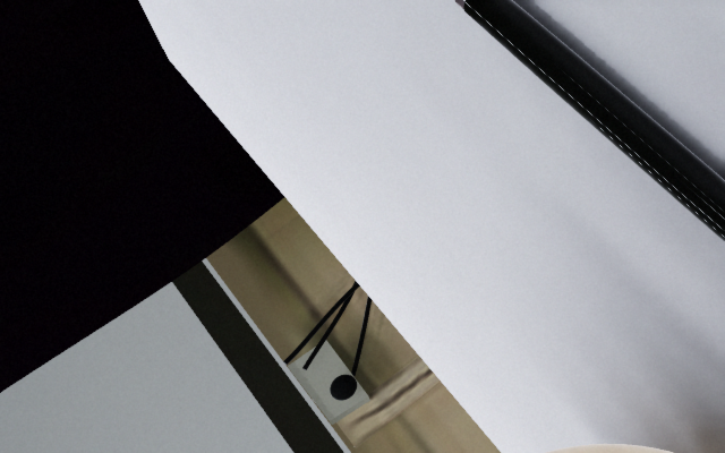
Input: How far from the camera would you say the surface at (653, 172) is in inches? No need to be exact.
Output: 5 in
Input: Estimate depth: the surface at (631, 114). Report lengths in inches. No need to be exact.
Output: 5 in
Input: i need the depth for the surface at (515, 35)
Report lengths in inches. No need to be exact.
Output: 6 in
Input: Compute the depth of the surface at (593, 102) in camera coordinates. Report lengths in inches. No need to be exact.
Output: 5 in
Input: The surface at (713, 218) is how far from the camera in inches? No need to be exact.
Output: 5 in
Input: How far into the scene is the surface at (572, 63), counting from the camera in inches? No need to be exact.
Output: 6 in
